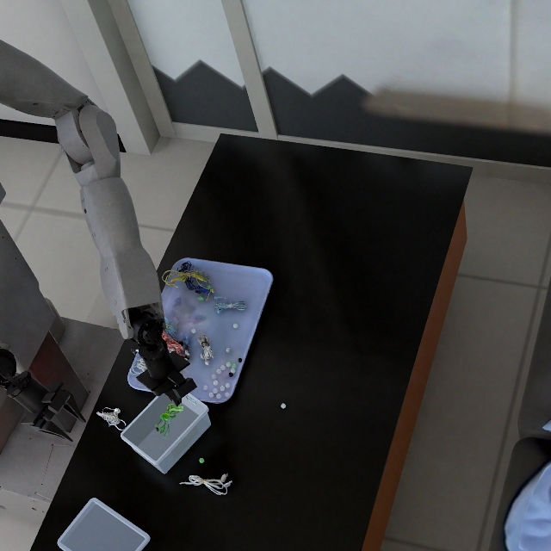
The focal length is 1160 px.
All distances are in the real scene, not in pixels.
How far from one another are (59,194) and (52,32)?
21.81 inches

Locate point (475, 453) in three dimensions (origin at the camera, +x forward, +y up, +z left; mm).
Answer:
(2928, -449, -505)

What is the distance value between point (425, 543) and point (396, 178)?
90.1 cm

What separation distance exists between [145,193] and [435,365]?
111.5 cm

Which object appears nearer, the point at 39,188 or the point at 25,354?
the point at 25,354

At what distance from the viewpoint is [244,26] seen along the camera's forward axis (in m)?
3.213

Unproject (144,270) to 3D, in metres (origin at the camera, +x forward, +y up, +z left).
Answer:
(2.391, 0.010, 0.271)

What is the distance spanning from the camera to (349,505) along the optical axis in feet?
7.964

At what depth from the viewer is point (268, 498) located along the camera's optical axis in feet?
8.106

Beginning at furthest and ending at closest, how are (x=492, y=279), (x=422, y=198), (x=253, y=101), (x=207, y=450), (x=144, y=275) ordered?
1. (x=253, y=101)
2. (x=492, y=279)
3. (x=422, y=198)
4. (x=207, y=450)
5. (x=144, y=275)

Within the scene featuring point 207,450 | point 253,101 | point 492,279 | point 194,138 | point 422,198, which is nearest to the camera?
point 207,450

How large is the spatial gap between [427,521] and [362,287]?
0.608m

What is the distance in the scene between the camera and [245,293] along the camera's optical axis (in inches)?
109.84

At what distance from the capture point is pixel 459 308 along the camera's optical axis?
318.3 centimetres

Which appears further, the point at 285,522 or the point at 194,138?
the point at 194,138

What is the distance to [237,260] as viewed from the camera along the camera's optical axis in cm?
285.4

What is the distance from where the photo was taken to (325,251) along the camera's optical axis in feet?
9.251

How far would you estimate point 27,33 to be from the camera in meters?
3.422

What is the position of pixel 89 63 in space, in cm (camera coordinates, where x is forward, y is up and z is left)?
(343.0, 62.8, 55.1)

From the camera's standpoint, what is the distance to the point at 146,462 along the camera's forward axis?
2.575 m

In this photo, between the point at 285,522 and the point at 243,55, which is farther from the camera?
the point at 243,55

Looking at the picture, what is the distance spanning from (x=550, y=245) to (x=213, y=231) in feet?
3.225

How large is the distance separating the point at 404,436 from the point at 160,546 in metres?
0.637
